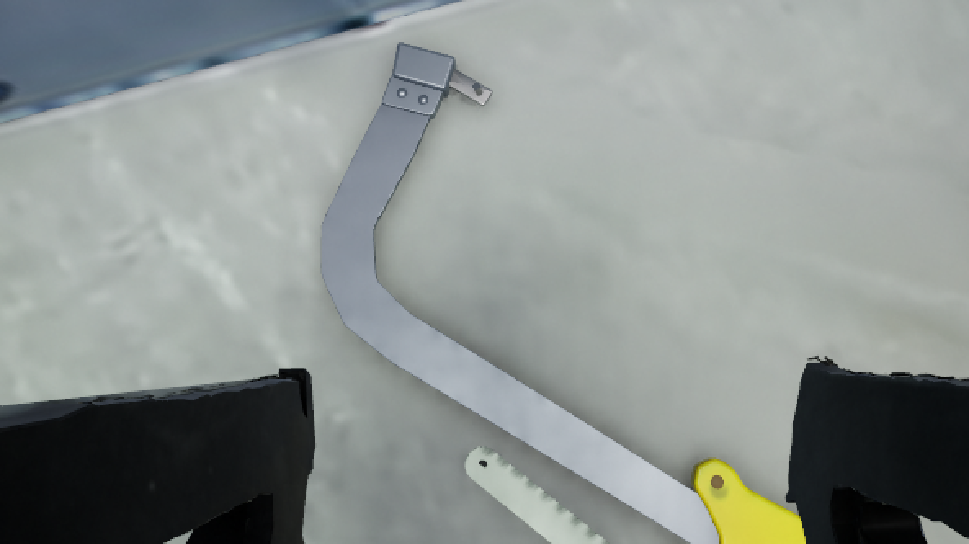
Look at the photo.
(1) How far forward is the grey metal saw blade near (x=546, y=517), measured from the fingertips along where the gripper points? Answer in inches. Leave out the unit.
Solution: 5.5
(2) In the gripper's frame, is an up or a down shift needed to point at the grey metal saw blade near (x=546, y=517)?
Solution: down
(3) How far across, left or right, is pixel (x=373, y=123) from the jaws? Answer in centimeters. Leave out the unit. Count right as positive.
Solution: -5.6
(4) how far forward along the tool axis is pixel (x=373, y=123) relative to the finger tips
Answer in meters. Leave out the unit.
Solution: 0.198
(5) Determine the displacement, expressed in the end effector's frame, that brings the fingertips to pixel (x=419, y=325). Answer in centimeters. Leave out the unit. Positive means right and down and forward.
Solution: (-3.8, 5.6, 16.4)
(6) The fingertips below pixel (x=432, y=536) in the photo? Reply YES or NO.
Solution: NO
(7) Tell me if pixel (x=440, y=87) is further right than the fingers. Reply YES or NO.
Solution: NO
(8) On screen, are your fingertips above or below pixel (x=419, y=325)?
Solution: below
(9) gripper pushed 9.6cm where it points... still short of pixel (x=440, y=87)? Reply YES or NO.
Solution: YES
